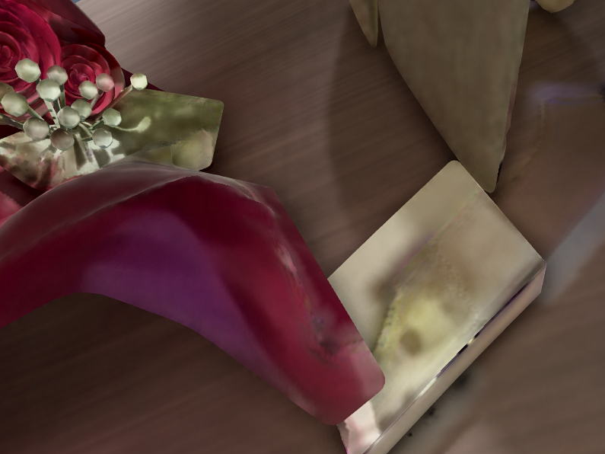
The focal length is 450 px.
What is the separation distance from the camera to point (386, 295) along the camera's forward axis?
129 mm

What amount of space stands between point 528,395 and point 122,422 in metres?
0.126

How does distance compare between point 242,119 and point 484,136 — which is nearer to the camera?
point 484,136

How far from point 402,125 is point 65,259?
135 mm

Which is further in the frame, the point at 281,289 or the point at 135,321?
the point at 135,321

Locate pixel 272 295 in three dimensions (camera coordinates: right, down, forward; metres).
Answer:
(-0.008, 0.018, 0.116)

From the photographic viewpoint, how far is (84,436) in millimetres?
152

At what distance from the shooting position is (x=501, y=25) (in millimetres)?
109

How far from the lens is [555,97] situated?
0.558 ft

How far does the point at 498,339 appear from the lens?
0.129m

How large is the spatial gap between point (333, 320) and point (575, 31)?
158mm

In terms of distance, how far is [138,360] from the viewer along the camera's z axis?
0.162m

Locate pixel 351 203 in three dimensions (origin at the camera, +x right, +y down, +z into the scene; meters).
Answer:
(0.019, -0.009, 0.172)

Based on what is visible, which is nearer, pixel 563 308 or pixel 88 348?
pixel 563 308

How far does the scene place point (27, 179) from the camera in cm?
16.6

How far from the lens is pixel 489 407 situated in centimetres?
12.0

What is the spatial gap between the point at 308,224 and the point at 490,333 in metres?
0.075
